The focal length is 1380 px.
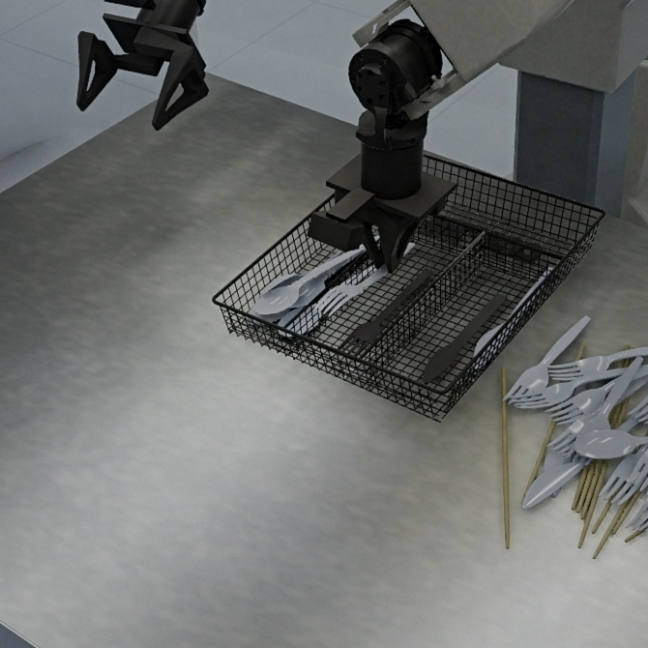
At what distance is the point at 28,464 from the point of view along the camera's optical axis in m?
1.22

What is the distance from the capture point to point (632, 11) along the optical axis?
5.489ft

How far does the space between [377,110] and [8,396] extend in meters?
0.44

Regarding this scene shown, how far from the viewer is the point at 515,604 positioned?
3.509ft

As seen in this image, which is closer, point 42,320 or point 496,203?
point 42,320

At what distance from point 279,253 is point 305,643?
1.511 feet

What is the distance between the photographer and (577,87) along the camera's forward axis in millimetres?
1753

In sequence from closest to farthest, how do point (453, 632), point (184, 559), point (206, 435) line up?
1. point (453, 632)
2. point (184, 559)
3. point (206, 435)

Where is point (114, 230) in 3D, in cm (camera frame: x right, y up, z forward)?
(-22.7, 10.1, 149.4)

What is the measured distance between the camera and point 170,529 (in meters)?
1.15

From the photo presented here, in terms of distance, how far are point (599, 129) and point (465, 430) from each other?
69.4 centimetres

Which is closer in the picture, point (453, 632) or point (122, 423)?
point (453, 632)

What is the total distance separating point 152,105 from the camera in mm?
1700

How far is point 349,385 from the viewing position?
1279 mm

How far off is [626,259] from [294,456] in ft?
1.41

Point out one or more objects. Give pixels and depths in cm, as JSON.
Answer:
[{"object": "white plastic spoon", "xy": [269, 301], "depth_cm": 135.0}, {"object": "black wire cutlery basket", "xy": [368, 335], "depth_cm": 132.6}, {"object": "white plastic fork", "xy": [370, 280], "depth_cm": 131.9}]

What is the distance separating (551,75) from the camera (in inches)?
68.67

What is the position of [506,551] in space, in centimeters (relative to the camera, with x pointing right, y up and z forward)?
(14.7, -18.4, 111.2)
